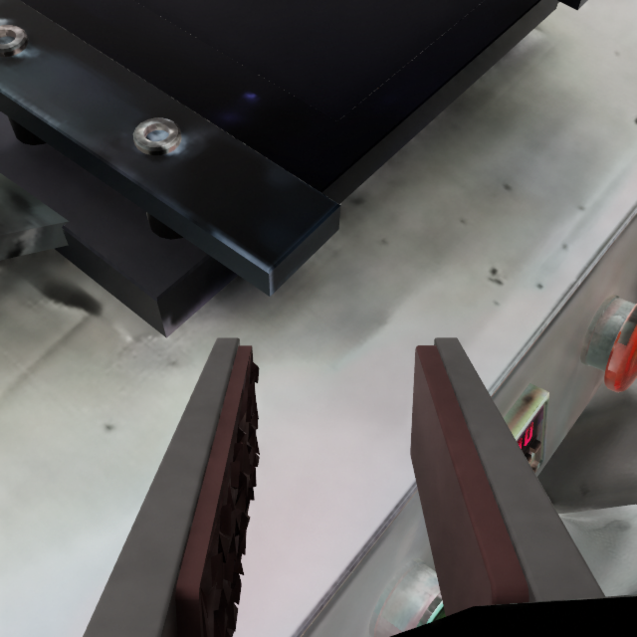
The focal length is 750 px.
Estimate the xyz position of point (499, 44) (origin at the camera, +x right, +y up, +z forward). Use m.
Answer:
(0.060, 0.091, 0.249)

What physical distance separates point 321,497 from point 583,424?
33.8 cm

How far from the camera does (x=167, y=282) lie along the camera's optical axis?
0.226 metres

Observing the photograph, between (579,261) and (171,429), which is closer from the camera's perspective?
(171,429)

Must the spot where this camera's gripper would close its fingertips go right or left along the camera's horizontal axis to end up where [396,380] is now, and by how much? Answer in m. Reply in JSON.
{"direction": "right", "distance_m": 0.022}

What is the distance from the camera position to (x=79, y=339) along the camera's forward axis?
0.238 metres

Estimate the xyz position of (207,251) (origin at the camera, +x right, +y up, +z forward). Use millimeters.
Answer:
(-30, 18, 201)

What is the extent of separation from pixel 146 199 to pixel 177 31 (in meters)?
0.071

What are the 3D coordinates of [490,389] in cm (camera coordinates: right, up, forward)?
(5.4, -2.2, 23.3)

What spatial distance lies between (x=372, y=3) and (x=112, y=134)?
11.5cm

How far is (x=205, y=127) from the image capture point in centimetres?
21.3

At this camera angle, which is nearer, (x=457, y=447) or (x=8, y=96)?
(x=457, y=447)

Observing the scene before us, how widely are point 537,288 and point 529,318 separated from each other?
0.043 ft

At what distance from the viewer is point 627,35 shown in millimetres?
334

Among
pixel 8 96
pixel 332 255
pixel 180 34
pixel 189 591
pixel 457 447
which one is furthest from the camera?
pixel 332 255

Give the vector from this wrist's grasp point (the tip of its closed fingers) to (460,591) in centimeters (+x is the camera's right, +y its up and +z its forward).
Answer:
(1.2, -1.5, -3.9)

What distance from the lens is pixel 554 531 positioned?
0.069m

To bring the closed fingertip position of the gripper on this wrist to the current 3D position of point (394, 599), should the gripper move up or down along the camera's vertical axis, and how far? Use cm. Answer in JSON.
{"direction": "down", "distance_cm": 7.4}

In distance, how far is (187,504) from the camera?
2.86 inches

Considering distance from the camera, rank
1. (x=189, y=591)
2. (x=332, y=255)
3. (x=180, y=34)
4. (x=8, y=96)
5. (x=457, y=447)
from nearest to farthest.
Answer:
(x=189, y=591) → (x=457, y=447) → (x=8, y=96) → (x=180, y=34) → (x=332, y=255)

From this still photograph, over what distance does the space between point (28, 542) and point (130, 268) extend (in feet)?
0.273

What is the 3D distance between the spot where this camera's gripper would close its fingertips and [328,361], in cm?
12.1

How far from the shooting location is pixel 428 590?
0.231m

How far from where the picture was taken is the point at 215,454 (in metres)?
0.083

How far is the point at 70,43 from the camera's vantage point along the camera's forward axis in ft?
0.759

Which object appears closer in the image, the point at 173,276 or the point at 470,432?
the point at 470,432

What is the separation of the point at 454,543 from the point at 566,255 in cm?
20.3
